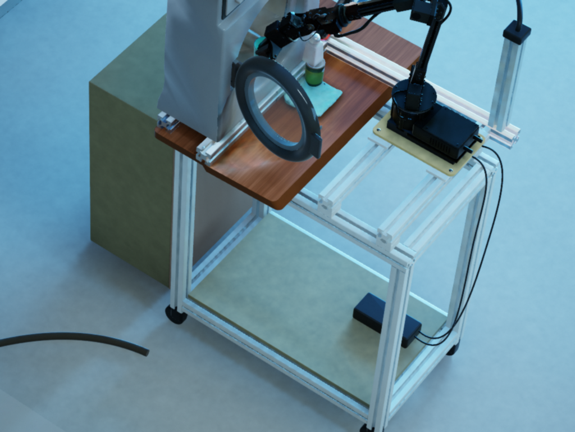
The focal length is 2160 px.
- What distance separates the green can at (315, 74) from the camera in feet? Leave out the unit.
= 16.1
- What distance separates the white container at (317, 52) from the camera in feet? Leave out the unit.
= 16.0
- What distance separates the grey washing machine door at (274, 88) from the camera in feet? Leave out the unit.
= 15.0
- What distance separates point (208, 95) from the camera in feet? Leave out the unit.
= 15.3
- What distance separates point (223, 250) from the camera in feet? Leave out the unit.
= 17.8
